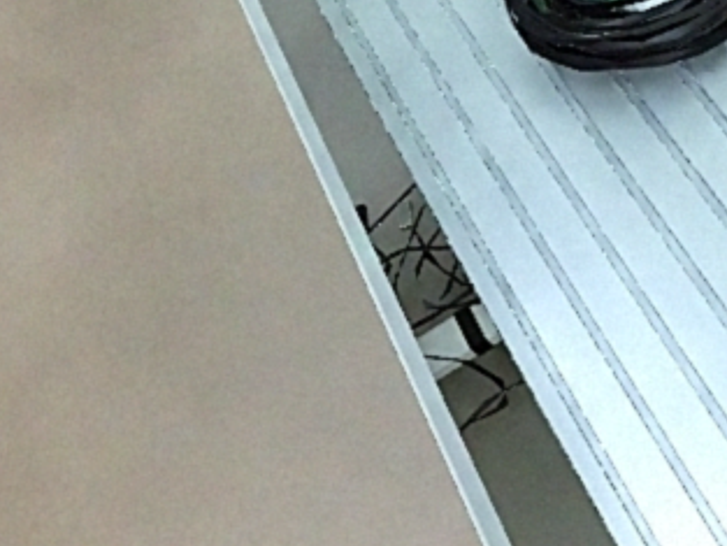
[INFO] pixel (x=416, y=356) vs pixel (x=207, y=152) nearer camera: pixel (x=416, y=356)
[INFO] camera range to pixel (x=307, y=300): 0.358 m
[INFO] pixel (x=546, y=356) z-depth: 0.470 m
